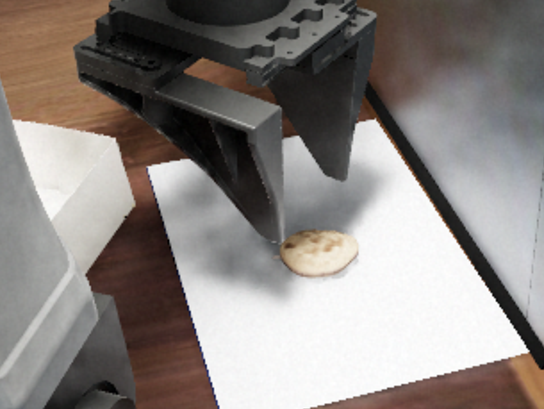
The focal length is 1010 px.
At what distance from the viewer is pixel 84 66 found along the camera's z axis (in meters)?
0.455

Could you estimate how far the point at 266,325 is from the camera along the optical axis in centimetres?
50.5

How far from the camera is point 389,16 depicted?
591 mm

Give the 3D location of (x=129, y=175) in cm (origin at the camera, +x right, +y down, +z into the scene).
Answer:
(-8.8, -1.7, 61.7)

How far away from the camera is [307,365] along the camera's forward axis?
0.483 m

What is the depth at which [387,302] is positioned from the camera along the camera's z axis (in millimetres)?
512

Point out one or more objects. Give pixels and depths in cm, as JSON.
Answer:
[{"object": "round cookie", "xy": [329, 252], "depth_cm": 53.0}]

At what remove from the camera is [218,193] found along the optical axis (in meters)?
0.592

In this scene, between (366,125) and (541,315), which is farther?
(366,125)

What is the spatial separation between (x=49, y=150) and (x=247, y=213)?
16.9 cm

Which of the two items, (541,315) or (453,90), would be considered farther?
(453,90)

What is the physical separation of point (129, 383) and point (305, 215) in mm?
259

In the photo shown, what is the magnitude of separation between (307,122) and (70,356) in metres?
0.254

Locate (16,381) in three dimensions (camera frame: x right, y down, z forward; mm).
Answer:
(-66, 46, 261)

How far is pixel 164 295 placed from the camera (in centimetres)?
53.0

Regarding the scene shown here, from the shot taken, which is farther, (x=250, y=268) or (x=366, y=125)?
(x=366, y=125)

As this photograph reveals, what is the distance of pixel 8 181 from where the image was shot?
0.840ft

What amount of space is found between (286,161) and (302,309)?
12.8cm
